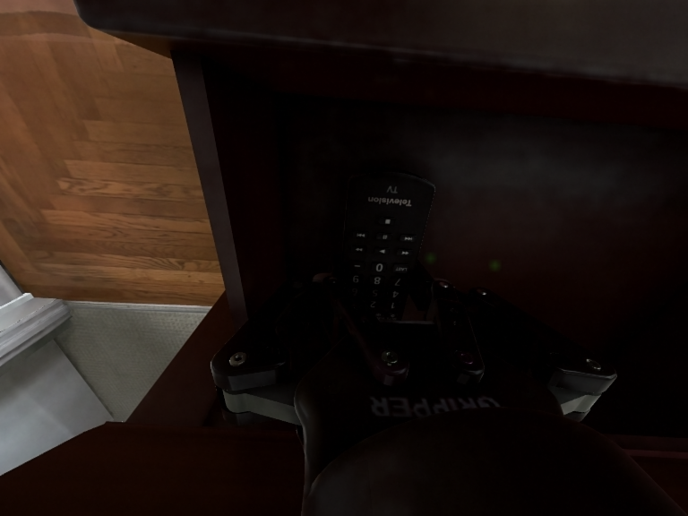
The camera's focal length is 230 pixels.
Is the point at 111,431 out past 5.4 cm from the camera? Write 1 for yes and 0 for no. 1
Is the point at 221,241 out past 5 cm from the camera? Write 1 for yes and 0 for no. 1
Is the point at 202,336 out past 28 cm from the camera? Write 1 for yes and 0 for no. 0
Is the point at 233,105 out past 20 cm from the camera? Write 1 for yes and 0 for no. 0
Is the point at 47,214 out past 41 cm from the camera? Write 1 for yes and 0 for no. 1
Is the point at 673,349 out past 10 cm from the camera? Write 1 for yes and 0 for no. 1
How far off is the point at 212,505 from whoever took this picture? Approximately 7.9 cm.
The point at 233,105 from the point at 221,241, distance? Approximately 5.1 cm.
